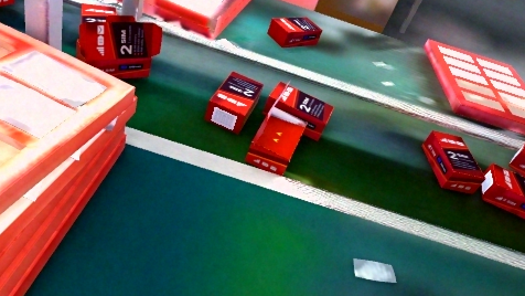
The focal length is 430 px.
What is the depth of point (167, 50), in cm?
110.3
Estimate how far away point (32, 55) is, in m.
0.643
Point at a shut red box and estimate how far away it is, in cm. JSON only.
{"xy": [288, 29], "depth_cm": 125.6}
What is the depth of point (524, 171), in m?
1.107
